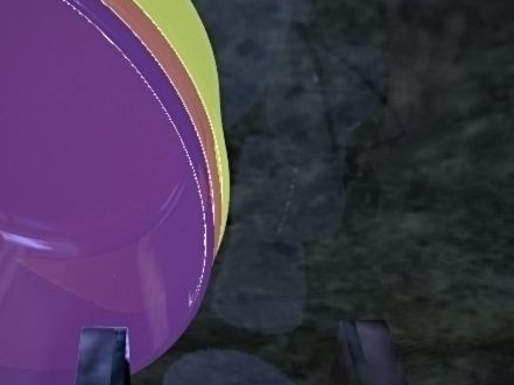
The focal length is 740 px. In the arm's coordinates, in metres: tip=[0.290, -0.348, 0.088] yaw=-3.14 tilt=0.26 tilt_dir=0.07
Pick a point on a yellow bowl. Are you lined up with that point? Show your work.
Yellow bowl: pixel (164, 0)
Where the gripper would land: (296, 105)
Error right in the picture ~ -0.026 m
Error up in the picture ~ 0.039 m
Picture right, in the arm's axes = (cos(yaw), sin(yaw)) = (cos(-3.14), sin(-3.14)) = (-1.000, -0.002)
Picture up, in the arm's axes = (-sin(yaw), cos(yaw)) = (0.002, -1.000)
Move = error right * picture right + error up * picture up = -0.026 * (-1.000, -0.002) + 0.039 * (0.002, -1.000) = (0.026, -0.039) m
New position = tip + move = (0.290, -0.348) + (0.026, -0.039) = (0.316, -0.387) m
Distance to move = sqrt(0.026**2 + (-0.039)**2) = 0.047 m
Lined up (within 0.02 m)? 0.047 >= 0.02, so no
